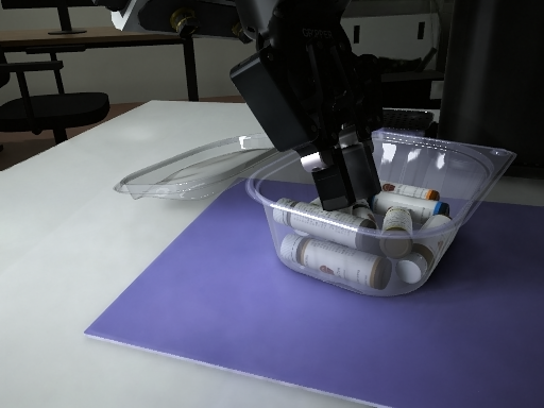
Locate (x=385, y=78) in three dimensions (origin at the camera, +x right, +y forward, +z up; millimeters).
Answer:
(428, 1731, 476)

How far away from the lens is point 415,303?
301mm

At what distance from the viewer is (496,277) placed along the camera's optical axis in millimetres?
322

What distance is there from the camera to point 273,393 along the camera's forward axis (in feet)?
0.80

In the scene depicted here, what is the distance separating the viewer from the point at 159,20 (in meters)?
0.32

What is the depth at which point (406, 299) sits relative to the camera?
306 millimetres

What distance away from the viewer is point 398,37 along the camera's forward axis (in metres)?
2.00

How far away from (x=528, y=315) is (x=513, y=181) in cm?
23.0

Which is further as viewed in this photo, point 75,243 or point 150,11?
point 75,243

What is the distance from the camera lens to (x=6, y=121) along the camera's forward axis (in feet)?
6.00

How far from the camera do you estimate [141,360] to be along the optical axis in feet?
0.89

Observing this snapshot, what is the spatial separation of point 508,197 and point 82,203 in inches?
16.82

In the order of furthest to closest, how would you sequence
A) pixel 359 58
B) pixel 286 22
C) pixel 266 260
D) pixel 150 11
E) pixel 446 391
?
pixel 266 260 → pixel 359 58 → pixel 150 11 → pixel 286 22 → pixel 446 391

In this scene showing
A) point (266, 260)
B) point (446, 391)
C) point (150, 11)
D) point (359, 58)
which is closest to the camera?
point (446, 391)

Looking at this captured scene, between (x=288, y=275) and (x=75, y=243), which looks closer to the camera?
(x=288, y=275)

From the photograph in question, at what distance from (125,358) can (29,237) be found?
203 millimetres

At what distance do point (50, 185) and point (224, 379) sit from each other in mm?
371

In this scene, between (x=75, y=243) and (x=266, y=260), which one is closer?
(x=266, y=260)

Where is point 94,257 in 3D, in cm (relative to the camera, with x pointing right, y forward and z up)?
(-14.7, 37.8, -4.4)

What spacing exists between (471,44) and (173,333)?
0.39 metres

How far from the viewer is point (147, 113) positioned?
803mm

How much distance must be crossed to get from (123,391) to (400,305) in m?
0.18

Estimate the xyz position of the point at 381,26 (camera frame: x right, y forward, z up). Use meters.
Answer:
(0.473, 1.968, 0.765)
